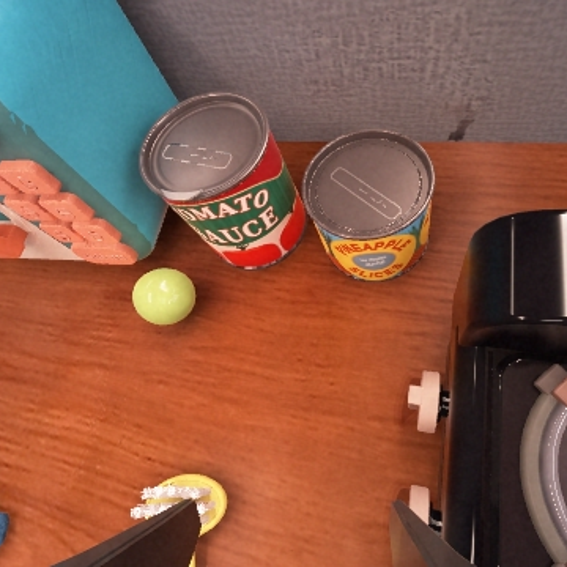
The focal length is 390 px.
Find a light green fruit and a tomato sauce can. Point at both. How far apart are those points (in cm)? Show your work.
Light green fruit: at (161, 301), depth ≈ 21.8 cm
Tomato sauce can: at (251, 238), depth ≈ 21.8 cm
Offset in the image plane ≈ 6.2 cm
Depth offset = 21.8 - 21.8 = 0.0 cm
Total distance = √(offset in the image plane² + depth offset²) = √(6.2² + 0.0²) = 6.2 cm
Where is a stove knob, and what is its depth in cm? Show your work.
Pixel: (427, 415)
Edges: (423, 371), (423, 431)
Apparent size = 431 - 371 = 60 px
Real size ≈ 2.5 cm
Distance from the camera = focal length · real size / apparent size = 390 · 2.5 / 60 = 16.2 cm
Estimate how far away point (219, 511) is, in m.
0.187
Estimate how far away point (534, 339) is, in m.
0.137
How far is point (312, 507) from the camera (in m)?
0.193
